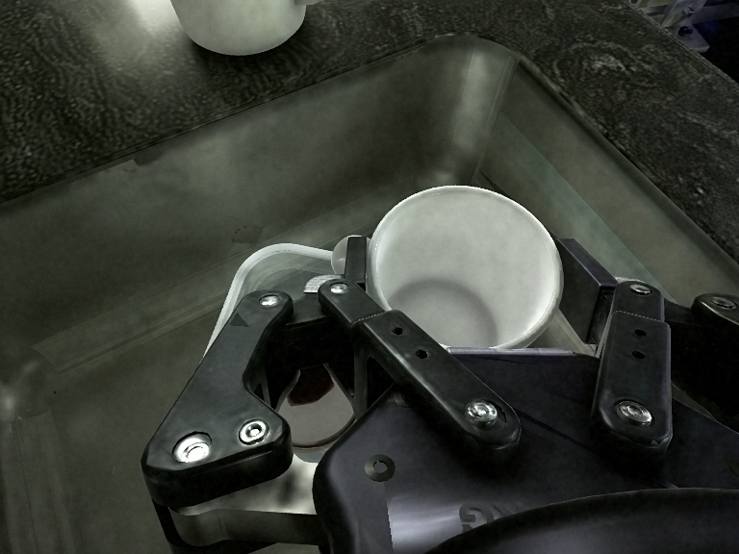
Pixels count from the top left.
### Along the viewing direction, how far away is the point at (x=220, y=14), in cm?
22

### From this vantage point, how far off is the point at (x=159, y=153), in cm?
22

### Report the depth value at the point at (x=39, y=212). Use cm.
22

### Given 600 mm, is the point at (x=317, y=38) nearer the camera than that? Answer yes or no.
yes

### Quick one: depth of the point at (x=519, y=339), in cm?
14

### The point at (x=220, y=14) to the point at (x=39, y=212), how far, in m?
0.14

